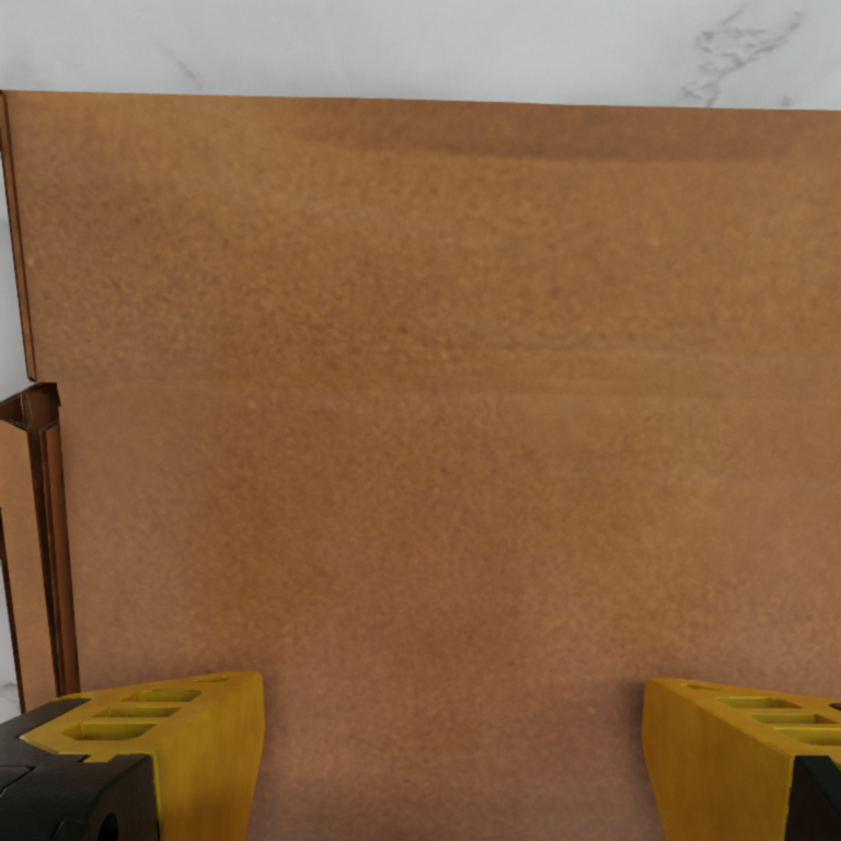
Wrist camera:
How far ahead of the fingertips is the surface at <548, 473>, measured along the gripper's pointing direction? Report lengths in mm. Leave out the unit. 6
How far ahead of the fingertips is the surface at <1, 260>, measured along the gripper's pointing direction? Report lengths in mm. Leave out the unit. 56
How far ahead of the fingertips is the surface at <313, 780>, measured along the gripper's pointing direction? Report lengths in mm. Leave out the unit. 7
